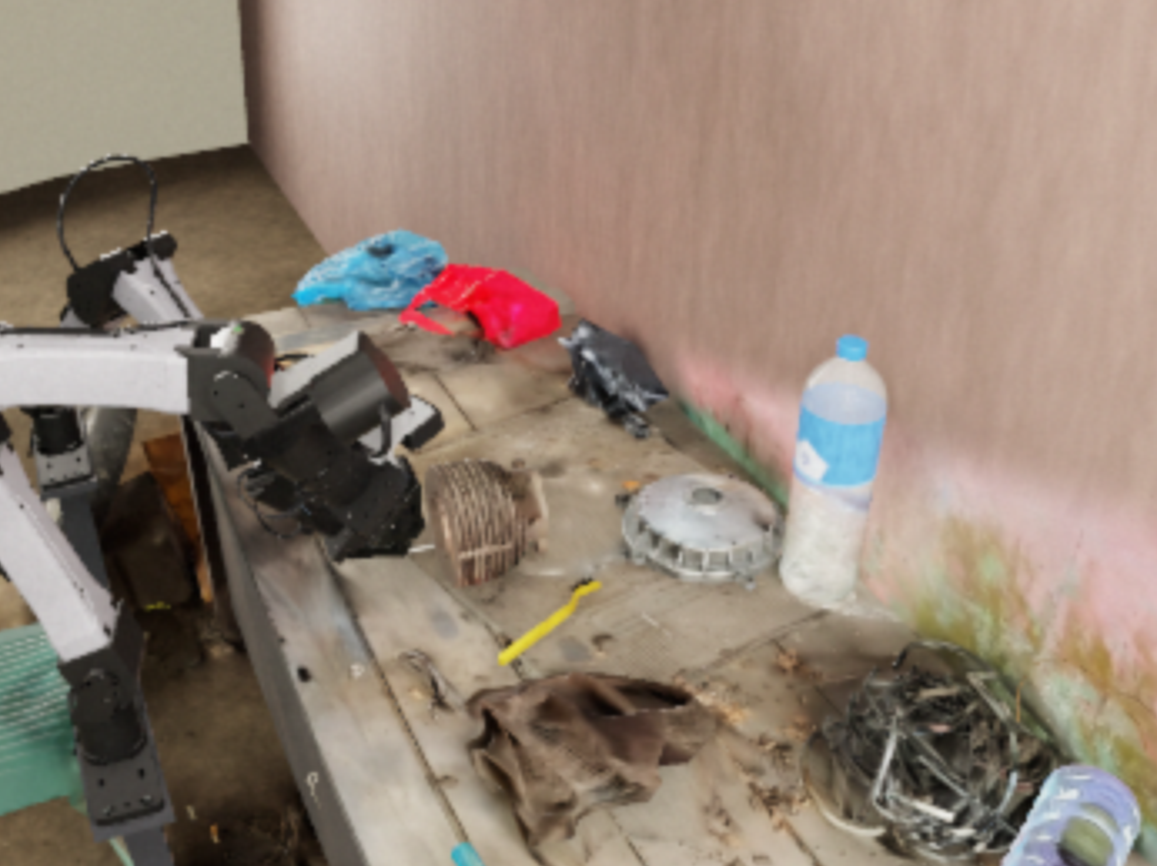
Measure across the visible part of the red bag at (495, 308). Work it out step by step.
Actual size ≈ 22.5 cm
Edges: (425, 290), (561, 325)
Apparent size = √((561 − 425)² + (325 − 290)²) = 140 px
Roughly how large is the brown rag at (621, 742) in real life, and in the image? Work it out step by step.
Actual size ≈ 22.9 cm
Edges: (478, 775), (715, 721)
Apparent size = √((715 − 478)² + (775 − 721)²) = 243 px
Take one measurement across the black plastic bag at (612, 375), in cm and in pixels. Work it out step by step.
Actual size ≈ 15.7 cm
Edges: (560, 338), (652, 404)
Apparent size = √((652 − 560)² + (404 − 338)²) = 113 px
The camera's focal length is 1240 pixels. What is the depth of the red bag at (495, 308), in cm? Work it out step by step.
Distance = focal length × actual size ÷ apparent size = 1240 × 22.5 ÷ 140 = 199.3 cm
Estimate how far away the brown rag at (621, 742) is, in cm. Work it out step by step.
Distance = focal length × actual size ÷ apparent size = 1240 × 22.9 ÷ 243 = 116.9 cm
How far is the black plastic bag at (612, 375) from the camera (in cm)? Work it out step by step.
Distance = focal length × actual size ÷ apparent size = 1240 × 15.7 ÷ 113 = 172.3 cm
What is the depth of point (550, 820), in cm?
106.6
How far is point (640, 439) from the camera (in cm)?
164.0
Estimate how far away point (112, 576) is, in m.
2.120
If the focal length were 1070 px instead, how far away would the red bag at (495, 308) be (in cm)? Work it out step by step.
Distance = focal length × actual size ÷ apparent size = 1070 × 22.5 ÷ 140 = 172.0 cm
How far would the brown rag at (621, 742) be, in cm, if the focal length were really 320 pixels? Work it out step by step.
Distance = focal length × actual size ÷ apparent size = 320 × 22.9 ÷ 243 = 30.2 cm
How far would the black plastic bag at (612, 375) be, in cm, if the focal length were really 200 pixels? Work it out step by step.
Distance = focal length × actual size ÷ apparent size = 200 × 15.7 ÷ 113 = 27.8 cm
